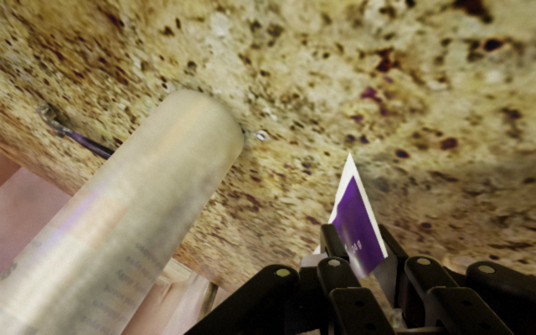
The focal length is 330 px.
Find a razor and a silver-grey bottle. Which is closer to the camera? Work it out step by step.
Razor: pixel (54, 121), depth ~ 28.1 cm
Silver-grey bottle: pixel (166, 173), depth ~ 14.9 cm
Comparison: 14.9 < 28.1
Answer: silver-grey bottle
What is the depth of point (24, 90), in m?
0.27
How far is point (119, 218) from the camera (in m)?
0.13
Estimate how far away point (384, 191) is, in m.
0.18
